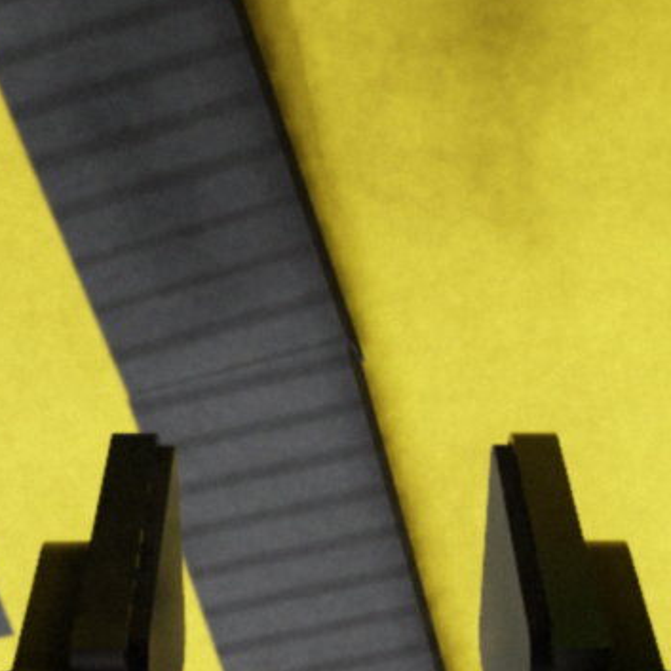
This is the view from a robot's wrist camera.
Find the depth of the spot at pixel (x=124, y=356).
Somewhere near 21.6 centimeters.
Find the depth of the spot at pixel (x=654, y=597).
Somewhere near 23.8 centimeters.
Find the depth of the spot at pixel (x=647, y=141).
Somewhere near 20.8 centimeters.
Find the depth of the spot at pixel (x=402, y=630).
Somewhere near 23.5 centimeters.
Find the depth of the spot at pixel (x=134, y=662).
Somewhere near 14.7 centimeters.
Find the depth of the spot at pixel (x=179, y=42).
Somewhere near 19.7 centimeters.
